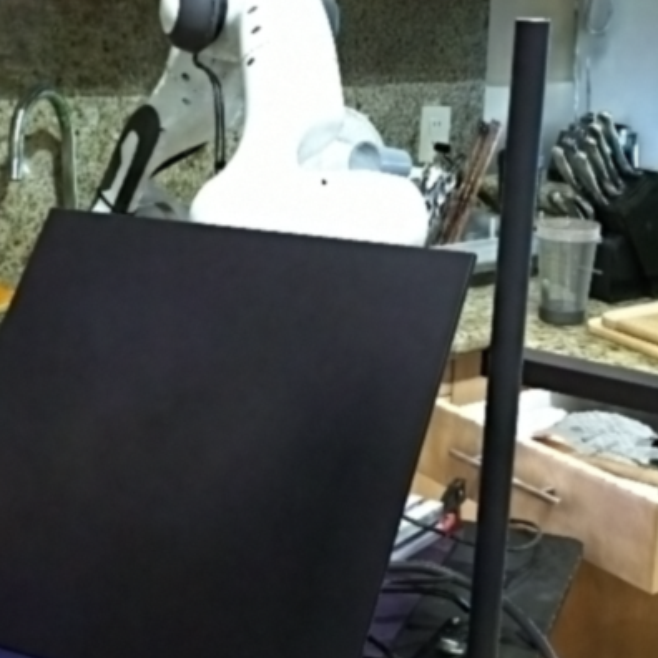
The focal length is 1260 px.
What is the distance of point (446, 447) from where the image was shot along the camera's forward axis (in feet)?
5.77

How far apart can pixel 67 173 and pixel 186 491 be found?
1194 millimetres

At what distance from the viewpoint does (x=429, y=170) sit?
7.008 feet

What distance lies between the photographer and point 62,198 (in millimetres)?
2169

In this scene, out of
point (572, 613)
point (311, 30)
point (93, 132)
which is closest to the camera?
point (311, 30)

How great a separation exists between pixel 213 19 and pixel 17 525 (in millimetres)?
655

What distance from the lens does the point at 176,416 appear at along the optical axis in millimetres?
1050

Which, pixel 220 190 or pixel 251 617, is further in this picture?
pixel 220 190

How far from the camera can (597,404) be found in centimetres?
199.1

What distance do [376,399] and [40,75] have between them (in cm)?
130.2

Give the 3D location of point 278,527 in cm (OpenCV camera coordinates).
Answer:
(-3.9, 15.4, 97.5)

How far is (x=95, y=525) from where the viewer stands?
1025 mm

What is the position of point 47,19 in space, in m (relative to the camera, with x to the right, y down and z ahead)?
(-0.464, -0.511, 2.080)

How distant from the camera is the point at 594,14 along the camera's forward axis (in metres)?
2.80

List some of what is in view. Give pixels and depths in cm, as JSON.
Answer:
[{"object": "clear plastic cup", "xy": [565, 240], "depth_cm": 195.1}]

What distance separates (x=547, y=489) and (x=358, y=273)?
62.9 cm

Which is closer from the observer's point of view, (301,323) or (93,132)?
(301,323)

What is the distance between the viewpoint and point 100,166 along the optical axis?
7.205 feet
